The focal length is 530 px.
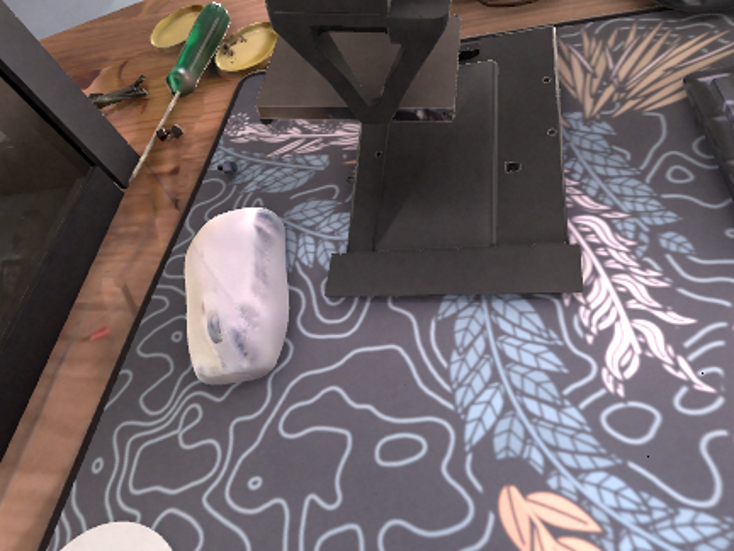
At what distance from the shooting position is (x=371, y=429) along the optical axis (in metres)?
0.263

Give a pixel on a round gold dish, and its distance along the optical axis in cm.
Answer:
(259, 31), 50.3 cm

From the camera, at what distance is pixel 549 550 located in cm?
21.5

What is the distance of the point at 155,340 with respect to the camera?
1.097ft

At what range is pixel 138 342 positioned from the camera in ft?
1.108

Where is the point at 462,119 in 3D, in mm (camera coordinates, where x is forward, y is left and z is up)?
(340, -62, 100)

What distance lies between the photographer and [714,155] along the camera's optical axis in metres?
0.283

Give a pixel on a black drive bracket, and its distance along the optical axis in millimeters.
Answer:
[417,228], 313 millimeters

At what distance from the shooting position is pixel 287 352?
30.1 centimetres

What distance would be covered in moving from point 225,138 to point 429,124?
17.6 centimetres

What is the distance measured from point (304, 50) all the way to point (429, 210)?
0.133 m

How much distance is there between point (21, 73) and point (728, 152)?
0.428 metres

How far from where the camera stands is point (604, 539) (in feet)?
0.695

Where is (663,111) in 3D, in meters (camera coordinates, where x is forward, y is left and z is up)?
(0.313, -0.175, 0.097)

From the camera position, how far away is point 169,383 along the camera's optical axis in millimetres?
314

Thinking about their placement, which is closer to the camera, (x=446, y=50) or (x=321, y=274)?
(x=446, y=50)

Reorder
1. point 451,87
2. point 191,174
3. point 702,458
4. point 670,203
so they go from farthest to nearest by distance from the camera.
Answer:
point 191,174
point 670,203
point 451,87
point 702,458

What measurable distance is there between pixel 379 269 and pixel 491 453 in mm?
116

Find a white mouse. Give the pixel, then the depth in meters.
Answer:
(255, 295), 0.291 meters

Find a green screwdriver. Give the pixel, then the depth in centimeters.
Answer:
(201,38), 49.2 centimeters

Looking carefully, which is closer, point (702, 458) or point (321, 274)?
point (702, 458)
